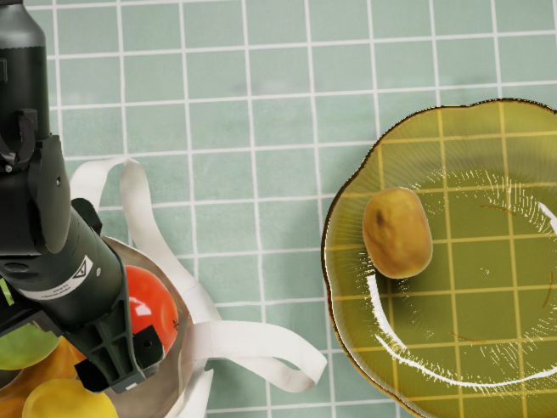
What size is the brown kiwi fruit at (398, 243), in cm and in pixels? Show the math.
Real size ≈ 6.6 cm
Opposite edges: (385, 189), (407, 277)
Apparent size = √((407 − 385)² + (277 − 189)²) = 91 px
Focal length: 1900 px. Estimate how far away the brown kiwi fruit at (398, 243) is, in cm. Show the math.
Depth = focal length × real size ÷ apparent size = 1900 × 6.6 ÷ 91 = 137.8 cm
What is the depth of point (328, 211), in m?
1.37
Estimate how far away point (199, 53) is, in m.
1.42
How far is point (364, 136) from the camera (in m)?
1.42
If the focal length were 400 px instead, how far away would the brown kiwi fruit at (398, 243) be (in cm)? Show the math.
Depth = focal length × real size ÷ apparent size = 400 × 6.6 ÷ 91 = 29.0 cm
